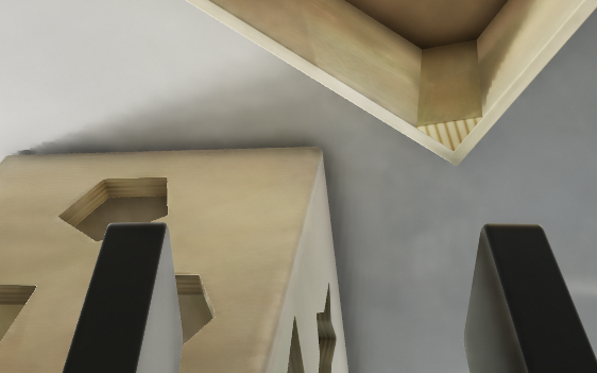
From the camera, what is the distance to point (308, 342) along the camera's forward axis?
10.91 inches

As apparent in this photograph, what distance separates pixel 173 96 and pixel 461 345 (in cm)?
17.2

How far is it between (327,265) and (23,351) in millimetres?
131

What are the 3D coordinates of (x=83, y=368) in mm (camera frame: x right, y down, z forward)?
(-21, 18, 75)

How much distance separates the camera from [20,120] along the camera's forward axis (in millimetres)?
328

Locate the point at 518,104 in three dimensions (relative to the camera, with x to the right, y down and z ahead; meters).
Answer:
(0.081, -0.030, 0.289)

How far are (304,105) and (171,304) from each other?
0.698 feet

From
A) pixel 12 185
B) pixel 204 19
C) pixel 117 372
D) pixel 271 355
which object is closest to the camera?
pixel 117 372

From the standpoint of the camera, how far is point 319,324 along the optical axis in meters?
0.331

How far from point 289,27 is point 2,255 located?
0.130 metres

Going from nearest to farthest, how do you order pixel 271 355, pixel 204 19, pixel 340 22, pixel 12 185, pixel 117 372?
1. pixel 117 372
2. pixel 271 355
3. pixel 340 22
4. pixel 204 19
5. pixel 12 185

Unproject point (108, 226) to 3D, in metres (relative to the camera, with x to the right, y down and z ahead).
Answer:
(-0.023, 0.005, 0.093)

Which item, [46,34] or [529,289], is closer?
[529,289]

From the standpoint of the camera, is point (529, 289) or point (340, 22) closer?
point (529, 289)

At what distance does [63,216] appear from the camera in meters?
0.294

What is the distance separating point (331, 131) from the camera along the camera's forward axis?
30.7 centimetres

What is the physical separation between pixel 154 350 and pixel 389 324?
0.928 feet

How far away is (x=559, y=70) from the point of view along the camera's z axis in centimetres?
27.9

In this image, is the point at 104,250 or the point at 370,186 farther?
the point at 370,186

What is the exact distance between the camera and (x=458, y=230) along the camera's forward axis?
1.061 feet

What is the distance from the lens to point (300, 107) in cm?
30.4

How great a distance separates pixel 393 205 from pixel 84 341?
251mm

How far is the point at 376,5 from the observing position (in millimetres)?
273
